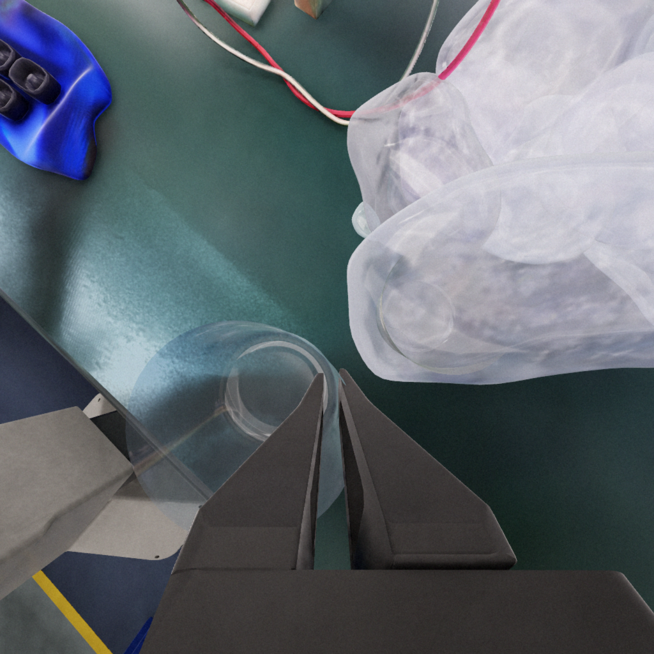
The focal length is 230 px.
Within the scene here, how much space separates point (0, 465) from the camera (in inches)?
11.50

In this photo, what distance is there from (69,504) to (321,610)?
1.594 feet

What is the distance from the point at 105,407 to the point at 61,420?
336 mm

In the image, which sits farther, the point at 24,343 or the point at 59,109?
the point at 24,343

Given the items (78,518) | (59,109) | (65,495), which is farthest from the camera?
(78,518)

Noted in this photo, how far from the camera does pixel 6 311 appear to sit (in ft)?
3.642

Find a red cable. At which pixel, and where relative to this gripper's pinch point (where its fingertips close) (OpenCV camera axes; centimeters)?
(492, 7), offset (10.1, -22.6, 2.8)

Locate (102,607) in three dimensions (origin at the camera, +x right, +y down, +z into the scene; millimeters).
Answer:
(-963, 1204, 983)

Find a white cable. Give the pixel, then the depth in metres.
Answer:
[315, 103], 0.231 metres

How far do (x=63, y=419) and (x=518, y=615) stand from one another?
596 mm

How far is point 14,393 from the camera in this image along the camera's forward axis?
3.540 ft

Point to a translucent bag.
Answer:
(421,309)

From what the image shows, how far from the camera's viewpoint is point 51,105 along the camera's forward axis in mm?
255

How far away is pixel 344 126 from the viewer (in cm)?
23.1

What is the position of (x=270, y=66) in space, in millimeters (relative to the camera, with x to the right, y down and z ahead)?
(-59, -270, 237)

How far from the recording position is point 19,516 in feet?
0.887

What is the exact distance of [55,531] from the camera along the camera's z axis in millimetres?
315

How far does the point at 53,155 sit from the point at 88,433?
412 millimetres

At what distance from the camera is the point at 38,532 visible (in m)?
0.271

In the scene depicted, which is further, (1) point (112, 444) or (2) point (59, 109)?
(1) point (112, 444)
